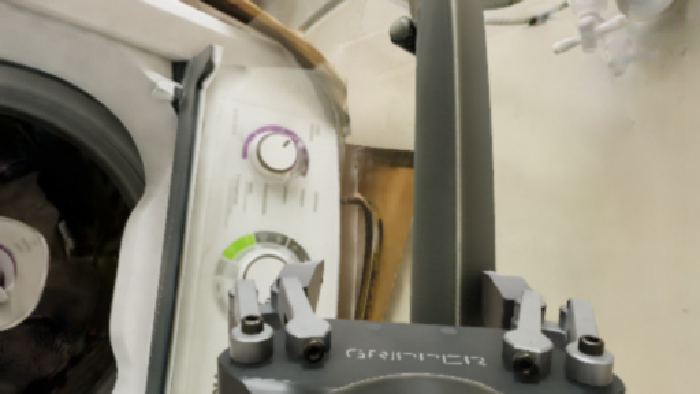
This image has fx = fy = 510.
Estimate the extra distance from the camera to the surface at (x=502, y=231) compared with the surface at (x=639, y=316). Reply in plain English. Close to 10.8 centimeters.
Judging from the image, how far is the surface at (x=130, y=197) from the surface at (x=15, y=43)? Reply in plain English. My estimate is 25.3 centimeters.
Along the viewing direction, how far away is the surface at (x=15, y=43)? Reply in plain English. It's 49.4 centimeters away.
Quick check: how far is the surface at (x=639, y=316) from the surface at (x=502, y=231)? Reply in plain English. Best guess: 14.8 centimeters.
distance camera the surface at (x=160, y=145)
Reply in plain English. Its depth is about 57.0 centimeters.
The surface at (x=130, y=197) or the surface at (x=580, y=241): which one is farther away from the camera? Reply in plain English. It's the surface at (x=130, y=197).
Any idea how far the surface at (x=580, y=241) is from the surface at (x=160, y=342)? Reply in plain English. I get 39.2 centimeters.
